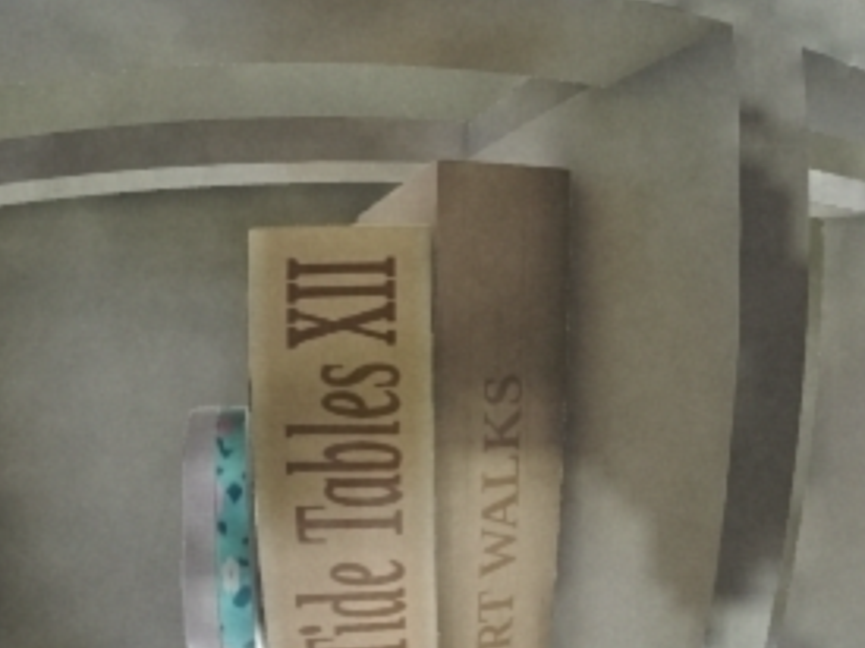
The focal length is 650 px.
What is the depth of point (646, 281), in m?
0.12
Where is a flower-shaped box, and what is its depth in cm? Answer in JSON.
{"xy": [199, 558], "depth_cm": 14.3}
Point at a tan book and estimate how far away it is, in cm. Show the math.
Pixel: (325, 608)
Endpoints: (258, 558), (436, 554)
Apparent size = √((436 - 258)² + (558 - 554)²) = 178 px
True size ≈ 4.0 cm
Depth = focal length · true size / apparent size = 650 · 4.0 / 178 = 14.6 cm
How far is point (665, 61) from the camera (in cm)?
10.6
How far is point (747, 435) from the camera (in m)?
0.10
